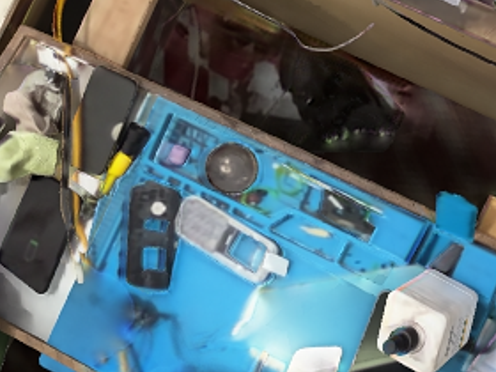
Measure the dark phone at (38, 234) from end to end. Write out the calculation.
True size ≈ 11.7 cm
Opposite edges: (19, 279), (60, 184)
Size in the image = √((60 − 19)² + (279 − 184)²) = 103 px
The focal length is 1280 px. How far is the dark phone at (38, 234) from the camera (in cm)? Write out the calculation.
Distance from the camera = focal length × true size ÷ size in the image = 1280 × 11.7 ÷ 103 = 145.4 cm
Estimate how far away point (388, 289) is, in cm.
136.5
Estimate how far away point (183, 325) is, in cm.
141.9
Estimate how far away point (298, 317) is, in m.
1.391
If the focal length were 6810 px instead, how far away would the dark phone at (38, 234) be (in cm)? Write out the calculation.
Distance from the camera = focal length × true size ÷ size in the image = 6810 × 11.7 ÷ 103 = 773.6 cm
